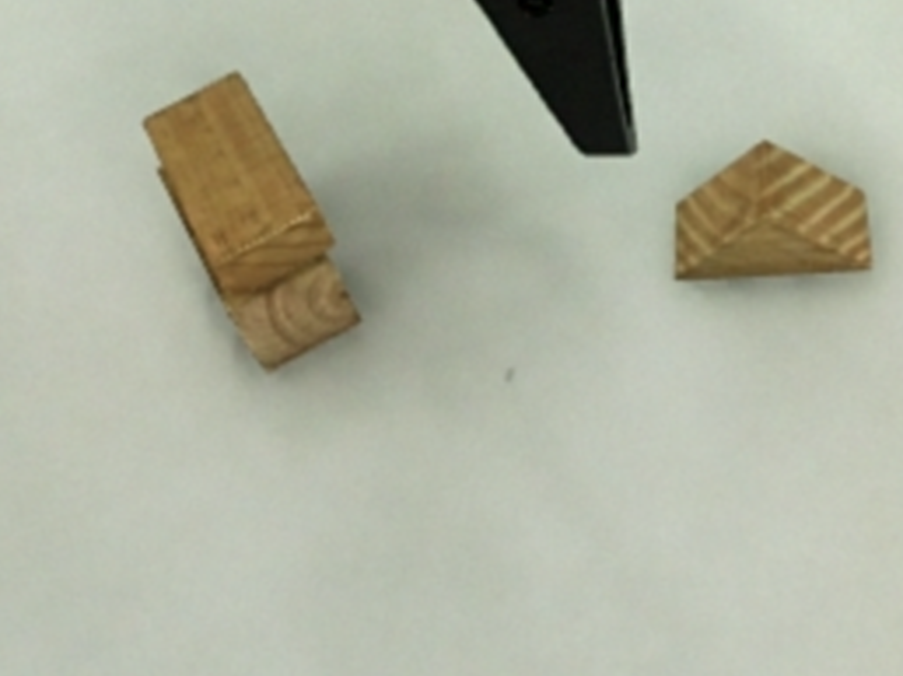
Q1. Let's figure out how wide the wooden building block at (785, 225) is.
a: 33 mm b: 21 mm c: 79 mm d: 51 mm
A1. a

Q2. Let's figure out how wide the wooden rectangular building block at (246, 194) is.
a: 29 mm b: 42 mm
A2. a

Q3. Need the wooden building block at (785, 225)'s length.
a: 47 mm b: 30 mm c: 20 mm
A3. a

